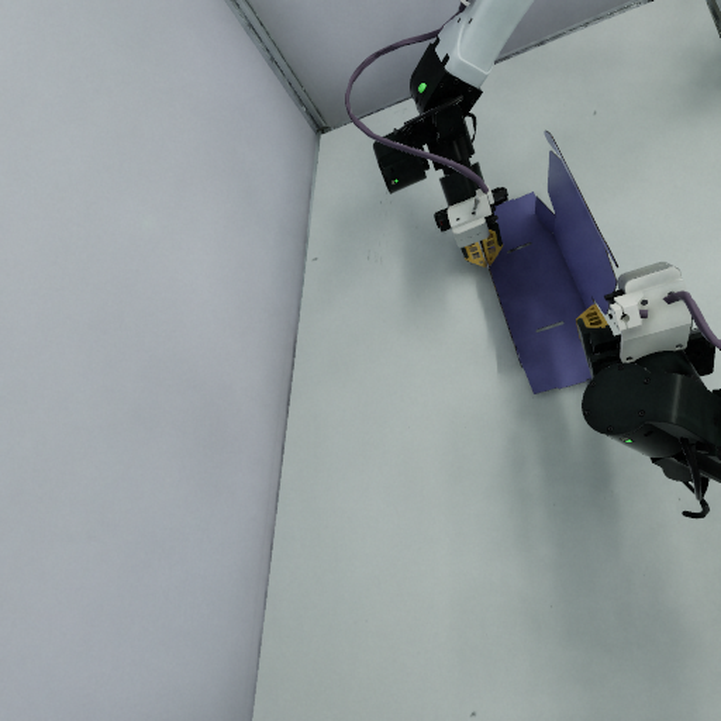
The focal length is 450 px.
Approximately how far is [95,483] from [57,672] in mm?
167

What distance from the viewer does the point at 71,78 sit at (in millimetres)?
510

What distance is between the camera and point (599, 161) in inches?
26.44

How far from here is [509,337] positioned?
633mm

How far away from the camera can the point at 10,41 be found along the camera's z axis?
0.456 m

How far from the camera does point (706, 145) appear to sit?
608 millimetres

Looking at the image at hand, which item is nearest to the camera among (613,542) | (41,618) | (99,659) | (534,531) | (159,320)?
(41,618)

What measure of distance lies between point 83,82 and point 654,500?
80.8 cm

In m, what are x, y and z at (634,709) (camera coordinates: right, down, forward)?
(0.268, 0.341, 0.436)

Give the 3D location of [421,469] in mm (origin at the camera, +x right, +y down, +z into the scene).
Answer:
(85, 152, 620)

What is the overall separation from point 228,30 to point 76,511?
83.1cm

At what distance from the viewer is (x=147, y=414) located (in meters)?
0.533

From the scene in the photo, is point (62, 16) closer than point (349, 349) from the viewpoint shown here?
Yes

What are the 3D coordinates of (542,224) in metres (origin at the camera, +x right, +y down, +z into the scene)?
(0.275, -0.205, 0.673)

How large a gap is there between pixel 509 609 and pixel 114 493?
46.0cm

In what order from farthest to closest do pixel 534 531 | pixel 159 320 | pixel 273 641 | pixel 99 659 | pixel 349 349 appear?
pixel 349 349
pixel 273 641
pixel 159 320
pixel 534 531
pixel 99 659

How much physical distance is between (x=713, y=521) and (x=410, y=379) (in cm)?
38.7

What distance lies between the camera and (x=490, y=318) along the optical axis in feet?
2.154

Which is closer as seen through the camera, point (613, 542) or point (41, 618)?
point (41, 618)

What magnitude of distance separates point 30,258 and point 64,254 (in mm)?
36

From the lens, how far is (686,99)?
0.645 meters

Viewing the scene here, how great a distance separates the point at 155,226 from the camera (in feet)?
1.928
